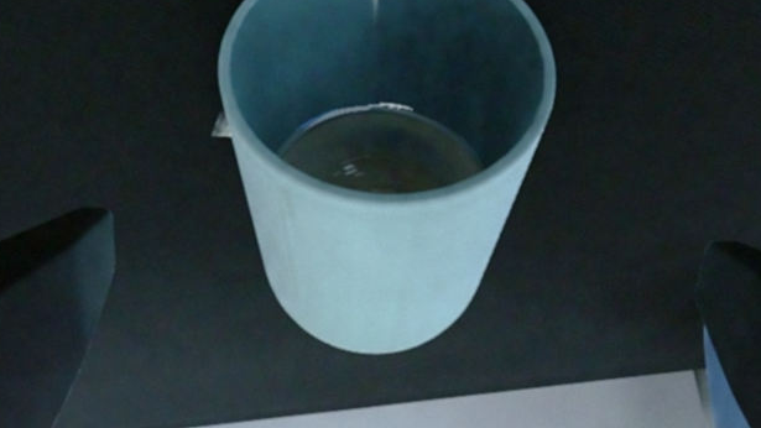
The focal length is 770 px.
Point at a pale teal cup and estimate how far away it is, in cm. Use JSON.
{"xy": [337, 67], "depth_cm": 21.3}
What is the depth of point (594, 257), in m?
0.31
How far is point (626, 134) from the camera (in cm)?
24.4
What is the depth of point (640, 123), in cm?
23.9
